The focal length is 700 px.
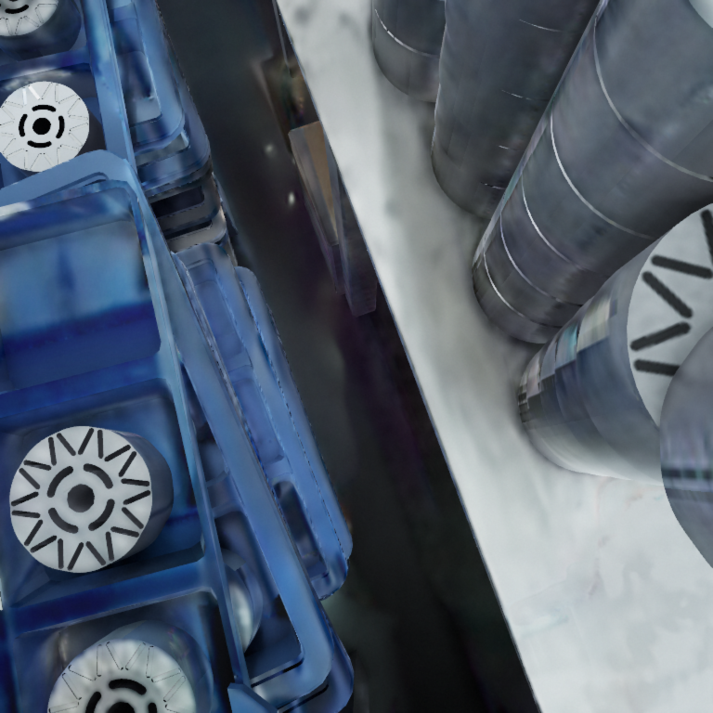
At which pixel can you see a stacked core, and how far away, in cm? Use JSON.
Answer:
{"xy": [614, 179], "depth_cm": 19.3}

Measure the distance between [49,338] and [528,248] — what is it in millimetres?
291

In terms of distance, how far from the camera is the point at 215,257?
0.700 meters

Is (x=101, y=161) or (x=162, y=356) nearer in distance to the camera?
(x=162, y=356)

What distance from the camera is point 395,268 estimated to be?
1.236ft

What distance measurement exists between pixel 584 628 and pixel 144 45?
22.80 inches

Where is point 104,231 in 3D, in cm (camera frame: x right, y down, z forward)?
(-15.4, -7.6, 42.5)

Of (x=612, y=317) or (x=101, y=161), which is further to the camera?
(x=101, y=161)

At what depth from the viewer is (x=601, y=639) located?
1.160 feet

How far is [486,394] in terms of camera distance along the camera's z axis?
1.210 feet

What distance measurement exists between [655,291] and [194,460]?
0.269 m

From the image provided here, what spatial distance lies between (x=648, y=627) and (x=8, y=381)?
14.93 inches

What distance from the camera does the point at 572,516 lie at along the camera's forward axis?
1.186 feet

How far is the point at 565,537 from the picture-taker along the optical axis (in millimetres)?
360

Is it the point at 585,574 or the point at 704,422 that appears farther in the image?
the point at 585,574

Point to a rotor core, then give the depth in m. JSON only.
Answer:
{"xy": [98, 486], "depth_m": 0.362}

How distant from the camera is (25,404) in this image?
0.378 m

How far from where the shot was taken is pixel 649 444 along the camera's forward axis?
17.4cm

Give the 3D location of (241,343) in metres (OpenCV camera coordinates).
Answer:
(-0.116, -0.014, 0.704)
